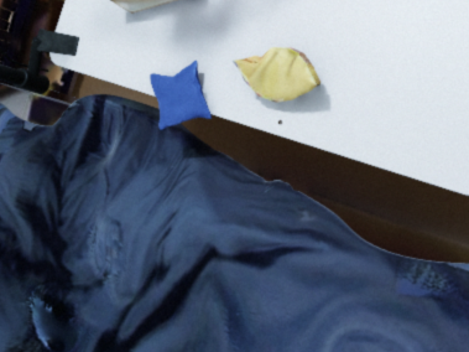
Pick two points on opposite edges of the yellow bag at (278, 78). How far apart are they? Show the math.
Real size ~ 7.8 cm
Opposite edges: (269, 49), (286, 100)
Size in pixels = sqrt((286 - 269)**2 + (100 - 49)**2) = 54 px
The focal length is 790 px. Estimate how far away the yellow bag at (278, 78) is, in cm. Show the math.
Depth = focal length * real size / size in pixels = 790 * 7.8 / 54 = 114.1 cm
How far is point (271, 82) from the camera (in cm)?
114.8
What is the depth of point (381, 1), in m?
1.141
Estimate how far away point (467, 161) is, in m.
1.053
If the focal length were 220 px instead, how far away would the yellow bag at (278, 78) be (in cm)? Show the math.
Depth = focal length * real size / size in pixels = 220 * 7.8 / 54 = 31.8 cm
